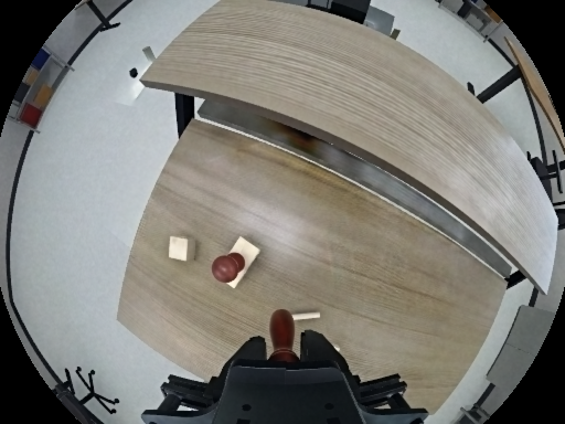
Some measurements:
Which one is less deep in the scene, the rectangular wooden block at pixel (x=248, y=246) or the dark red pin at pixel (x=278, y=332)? the dark red pin
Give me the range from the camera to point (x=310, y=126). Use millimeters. around 145mm
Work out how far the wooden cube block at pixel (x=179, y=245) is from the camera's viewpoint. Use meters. around 0.238m
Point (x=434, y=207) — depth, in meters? around 0.270m
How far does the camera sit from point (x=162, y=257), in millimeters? around 266mm
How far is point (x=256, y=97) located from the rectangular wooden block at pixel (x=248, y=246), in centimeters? around 16.4cm
